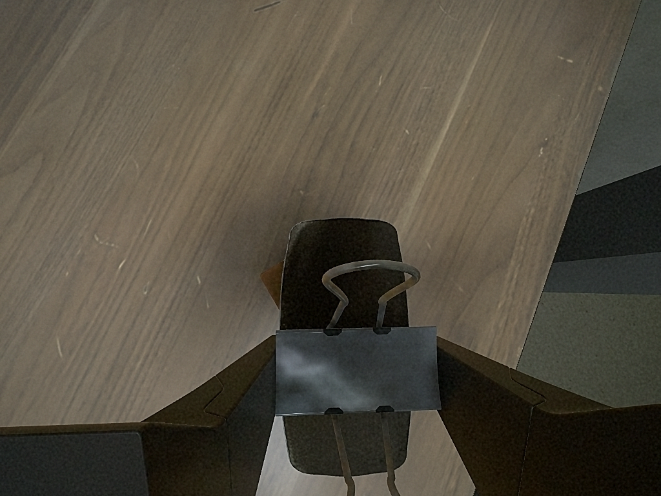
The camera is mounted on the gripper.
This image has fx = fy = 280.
the binder clip seen at (372, 354) z-depth - 9 cm
camera proximity point (361, 383) vs point (182, 107) - point (361, 383)
depth to point (624, 302) - 110 cm
measured depth of point (279, 101) - 21 cm
the binder clip seen at (372, 354) → point (361, 383) length - 1 cm
deeper of point (343, 179) and point (346, 237) - point (343, 179)
